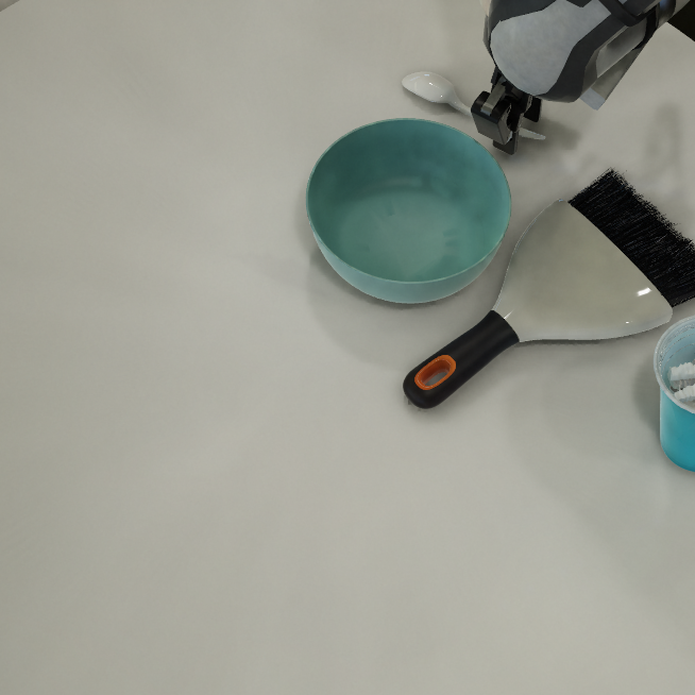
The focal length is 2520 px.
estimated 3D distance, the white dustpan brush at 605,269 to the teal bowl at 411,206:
0.6 ft
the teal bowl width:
0.6 ft
